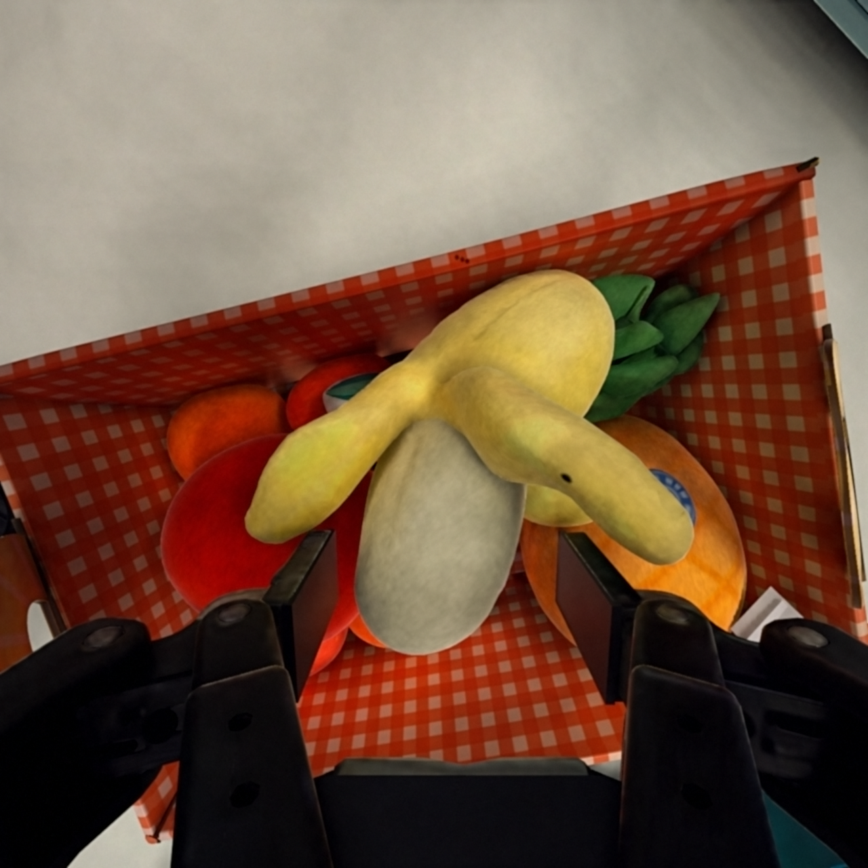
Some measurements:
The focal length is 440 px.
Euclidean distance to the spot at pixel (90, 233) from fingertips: 23.9 centimetres
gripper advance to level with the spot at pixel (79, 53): 11.4 centimetres
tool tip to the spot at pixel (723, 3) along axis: 11.2 centimetres
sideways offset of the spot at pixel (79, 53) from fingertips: left by 16.8 centimetres
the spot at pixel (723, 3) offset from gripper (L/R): right by 12.7 centimetres
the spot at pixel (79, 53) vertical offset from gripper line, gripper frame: up by 19.5 centimetres
